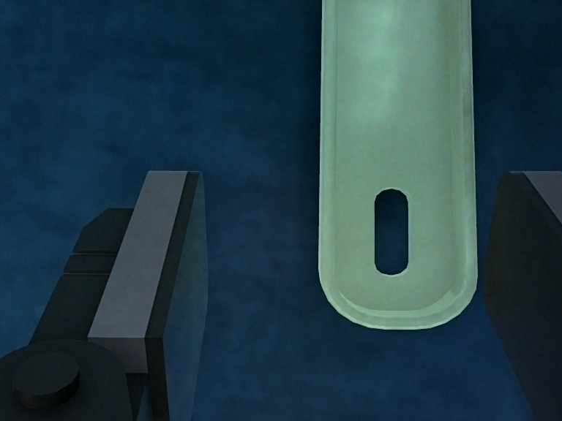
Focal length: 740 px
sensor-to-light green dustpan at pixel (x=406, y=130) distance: 11.9 centimeters
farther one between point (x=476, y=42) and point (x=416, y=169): point (x=476, y=42)
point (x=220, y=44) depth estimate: 14.2 centimeters
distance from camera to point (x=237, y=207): 14.3 centimeters
